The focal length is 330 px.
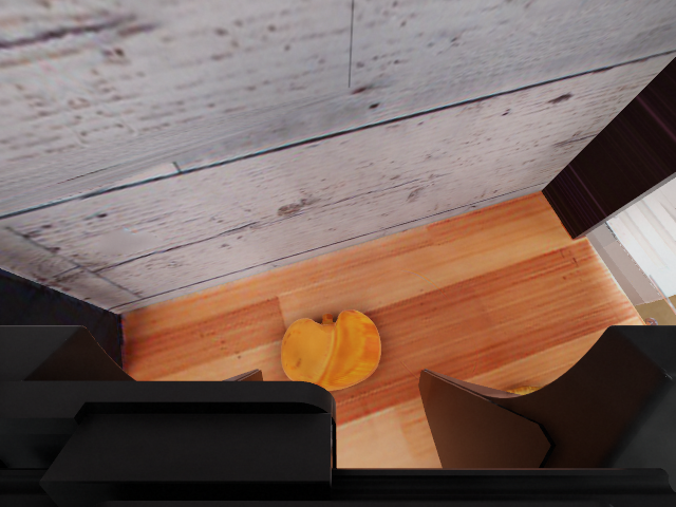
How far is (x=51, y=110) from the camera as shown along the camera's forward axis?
9.3 cm

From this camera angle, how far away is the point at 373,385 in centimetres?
21.2

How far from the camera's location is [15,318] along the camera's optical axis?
14.7 centimetres

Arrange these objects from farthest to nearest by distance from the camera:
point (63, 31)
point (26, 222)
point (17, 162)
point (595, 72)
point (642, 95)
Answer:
point (642, 95) → point (595, 72) → point (26, 222) → point (17, 162) → point (63, 31)

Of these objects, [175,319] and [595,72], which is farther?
[175,319]

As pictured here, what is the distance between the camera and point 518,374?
0.707ft

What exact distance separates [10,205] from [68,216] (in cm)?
1.7

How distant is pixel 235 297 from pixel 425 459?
157mm

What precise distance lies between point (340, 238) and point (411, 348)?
8.7 cm

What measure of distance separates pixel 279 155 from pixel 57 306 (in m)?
0.144

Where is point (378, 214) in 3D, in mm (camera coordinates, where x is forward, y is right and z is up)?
(216, 26, 25)

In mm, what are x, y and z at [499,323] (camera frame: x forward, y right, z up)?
(228, 110, -48)

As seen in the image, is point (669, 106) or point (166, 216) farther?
point (669, 106)

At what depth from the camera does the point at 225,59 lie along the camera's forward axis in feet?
0.313

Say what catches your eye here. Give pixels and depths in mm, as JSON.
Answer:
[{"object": "orange toy pumpkin", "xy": [317, 354], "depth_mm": 194}]

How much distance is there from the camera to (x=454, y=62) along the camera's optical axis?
12.3cm

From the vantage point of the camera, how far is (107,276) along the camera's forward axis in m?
0.180

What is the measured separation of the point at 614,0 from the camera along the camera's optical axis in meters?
0.120
